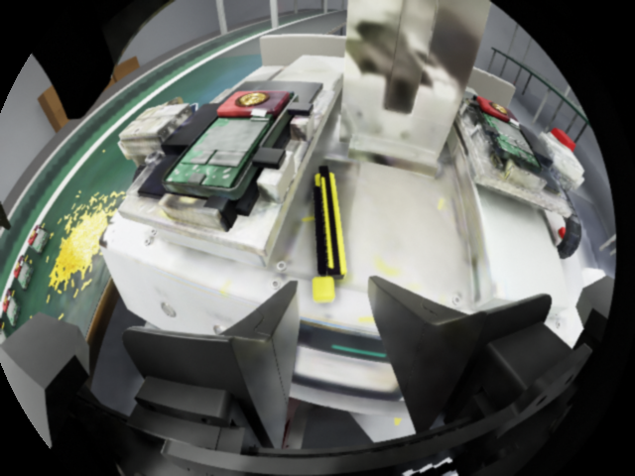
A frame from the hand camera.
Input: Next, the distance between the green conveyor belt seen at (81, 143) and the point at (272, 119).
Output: 86.5 centimetres.
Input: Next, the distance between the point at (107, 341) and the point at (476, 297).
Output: 156.4 centimetres.
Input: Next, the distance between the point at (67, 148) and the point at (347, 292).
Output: 106.0 centimetres.
